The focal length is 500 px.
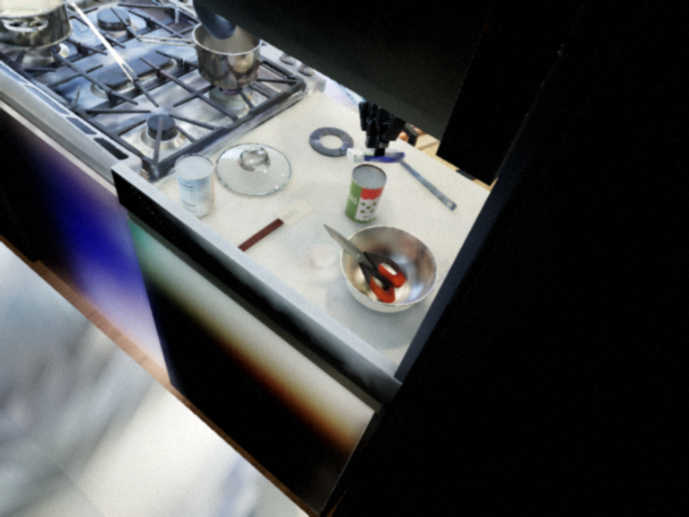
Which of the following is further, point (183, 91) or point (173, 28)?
point (173, 28)

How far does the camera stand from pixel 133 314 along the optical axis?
1.601 m

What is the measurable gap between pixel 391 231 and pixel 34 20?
101.2 centimetres

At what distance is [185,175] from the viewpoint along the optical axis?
991 millimetres

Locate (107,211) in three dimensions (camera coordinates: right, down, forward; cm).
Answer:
(-56.9, -11.3, 120.3)

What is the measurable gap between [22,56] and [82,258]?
1.983ft

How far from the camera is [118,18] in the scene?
142.4 cm

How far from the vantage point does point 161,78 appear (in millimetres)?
1306

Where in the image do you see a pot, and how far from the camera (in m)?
[218,62], 1.224 m

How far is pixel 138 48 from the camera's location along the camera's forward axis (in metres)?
1.470

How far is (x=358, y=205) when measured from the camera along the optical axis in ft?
3.580

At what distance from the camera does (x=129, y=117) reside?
1275 mm

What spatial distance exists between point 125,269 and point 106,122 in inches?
15.47

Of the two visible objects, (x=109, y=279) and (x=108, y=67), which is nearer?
(x=108, y=67)

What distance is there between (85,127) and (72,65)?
0.261 metres

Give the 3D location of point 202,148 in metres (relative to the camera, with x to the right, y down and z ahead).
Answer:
(-0.329, -0.254, 1.159)

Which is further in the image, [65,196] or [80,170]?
[65,196]

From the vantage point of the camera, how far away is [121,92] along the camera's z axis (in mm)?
1318

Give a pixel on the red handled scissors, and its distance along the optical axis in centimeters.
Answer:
(366, 267), 99.1 centimeters
